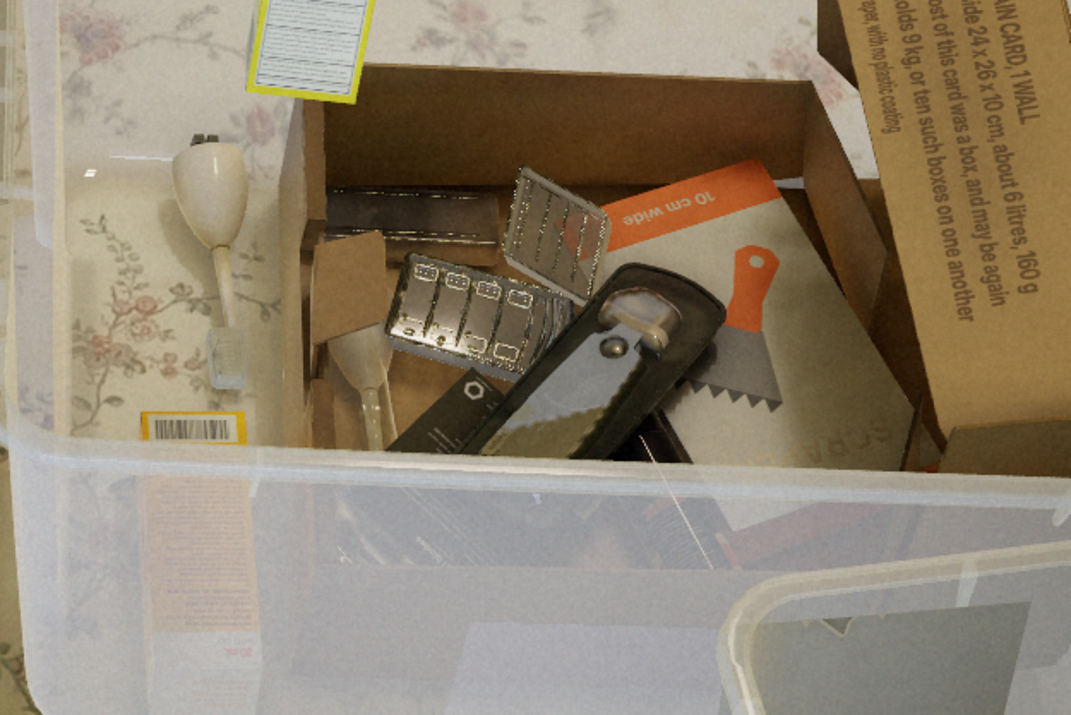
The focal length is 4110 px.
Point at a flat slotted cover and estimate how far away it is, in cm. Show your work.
Location: (549, 251)
Edge pixels: (509, 210), (604, 264)
Size in the image = √((604 - 509)² + (264 - 210)²) = 109 px
Actual size ≈ 5.3 cm
Depth = focal length · actual size / size in the image = 4110 · 5.3 / 109 = 199.8 cm
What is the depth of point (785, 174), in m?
2.019
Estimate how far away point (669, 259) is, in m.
1.945
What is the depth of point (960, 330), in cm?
170.4
